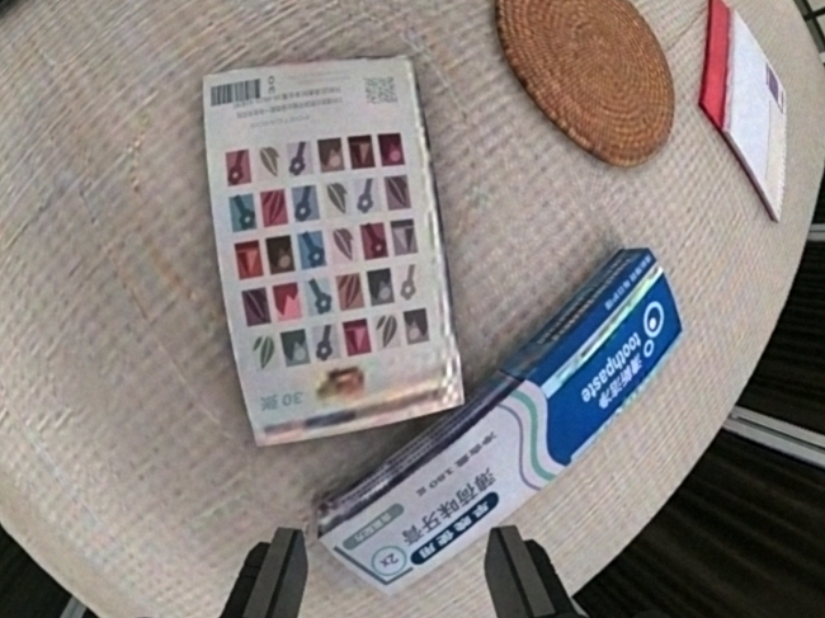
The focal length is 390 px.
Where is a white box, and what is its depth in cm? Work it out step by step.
Position in the image: (298, 213)
Edge pixels: (218, 262), (442, 230)
Apparent size = √((442 − 218)² + (262 − 230)²) = 226 px
Actual size ≈ 9.7 cm
Depth = focal length × actual size / apparent size = 390 × 9.7 / 226 = 16.7 cm
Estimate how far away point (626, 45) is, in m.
0.20
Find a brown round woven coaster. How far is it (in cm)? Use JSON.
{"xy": [607, 71], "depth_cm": 19.4}
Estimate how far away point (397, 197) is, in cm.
16.3
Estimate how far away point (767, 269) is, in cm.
25.9
